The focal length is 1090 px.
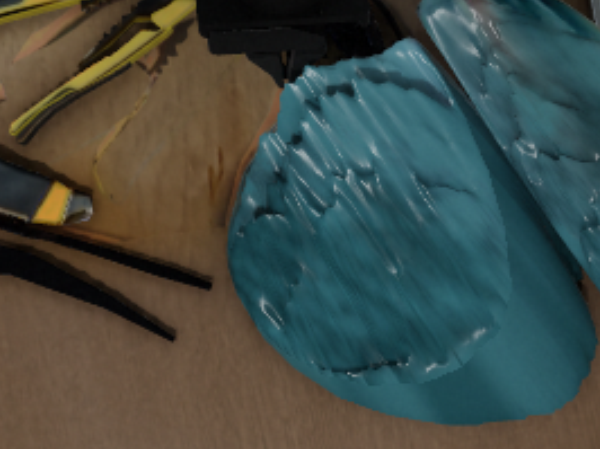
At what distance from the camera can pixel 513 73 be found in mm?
664

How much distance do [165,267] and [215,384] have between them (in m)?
0.086

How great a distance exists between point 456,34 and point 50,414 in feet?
1.201

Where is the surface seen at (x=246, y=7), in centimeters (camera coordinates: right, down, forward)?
(-3.1, -12.8, 64.3)

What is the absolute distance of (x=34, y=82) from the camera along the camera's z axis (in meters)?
0.757

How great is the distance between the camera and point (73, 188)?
29.74 inches

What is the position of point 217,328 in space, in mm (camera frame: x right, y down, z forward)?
(-55, 70, 753)

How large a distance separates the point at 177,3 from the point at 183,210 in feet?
0.460

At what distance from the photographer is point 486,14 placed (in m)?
0.662

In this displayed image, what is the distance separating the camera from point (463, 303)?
27.87 inches

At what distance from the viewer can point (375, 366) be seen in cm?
73.9

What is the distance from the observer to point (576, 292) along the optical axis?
2.411 feet

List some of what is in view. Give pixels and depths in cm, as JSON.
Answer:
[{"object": "teal elongated mound", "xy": [522, 57], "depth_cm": 66.8}]

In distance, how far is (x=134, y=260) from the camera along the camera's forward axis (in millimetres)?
747
